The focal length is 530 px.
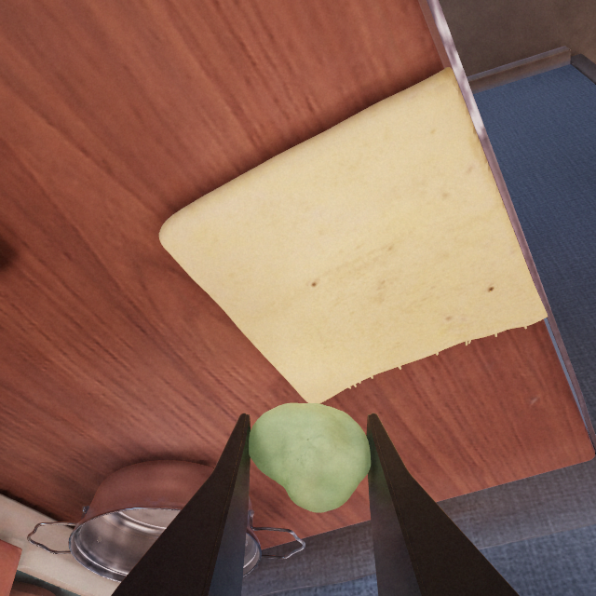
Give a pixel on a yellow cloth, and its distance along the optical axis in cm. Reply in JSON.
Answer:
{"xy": [311, 253], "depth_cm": 17.4}

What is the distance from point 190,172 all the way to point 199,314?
0.061 meters

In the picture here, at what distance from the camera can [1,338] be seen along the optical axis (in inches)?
8.42

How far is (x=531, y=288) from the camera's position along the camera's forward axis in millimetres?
187

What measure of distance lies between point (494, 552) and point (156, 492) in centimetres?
23.8

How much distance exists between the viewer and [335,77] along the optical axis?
147 millimetres

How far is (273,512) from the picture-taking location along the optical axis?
31.4 cm

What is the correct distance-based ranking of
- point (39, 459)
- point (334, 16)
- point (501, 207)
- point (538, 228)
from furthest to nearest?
point (538, 228) > point (39, 459) > point (501, 207) > point (334, 16)

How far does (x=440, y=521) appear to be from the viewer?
0.408ft

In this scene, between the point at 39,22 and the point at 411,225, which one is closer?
the point at 39,22

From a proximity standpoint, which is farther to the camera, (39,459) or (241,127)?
(39,459)

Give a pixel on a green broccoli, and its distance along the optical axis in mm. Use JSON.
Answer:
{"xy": [316, 475], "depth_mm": 151}

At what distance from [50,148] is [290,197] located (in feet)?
0.244

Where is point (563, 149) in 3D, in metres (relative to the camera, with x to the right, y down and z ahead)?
(0.334, -0.187, 0.660)

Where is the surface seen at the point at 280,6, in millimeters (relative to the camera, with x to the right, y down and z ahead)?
(-4, -75, 135)

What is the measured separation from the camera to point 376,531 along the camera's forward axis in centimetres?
15.2

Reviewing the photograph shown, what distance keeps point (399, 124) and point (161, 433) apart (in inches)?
7.38

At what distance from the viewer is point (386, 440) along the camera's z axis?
153 millimetres

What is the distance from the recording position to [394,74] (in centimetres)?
14.7
